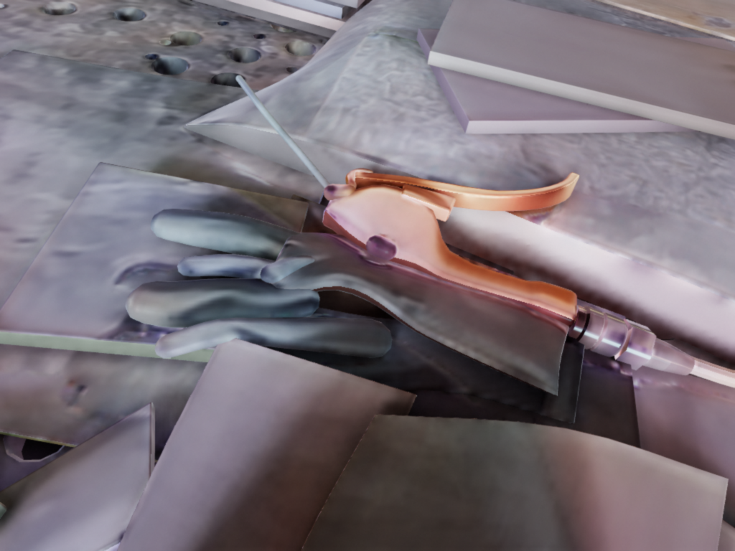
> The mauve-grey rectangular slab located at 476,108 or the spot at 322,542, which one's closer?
The spot at 322,542.
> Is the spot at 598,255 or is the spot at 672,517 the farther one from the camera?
The spot at 598,255.
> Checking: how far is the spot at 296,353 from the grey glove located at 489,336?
0.086 m.
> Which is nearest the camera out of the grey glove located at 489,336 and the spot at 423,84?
The grey glove located at 489,336.
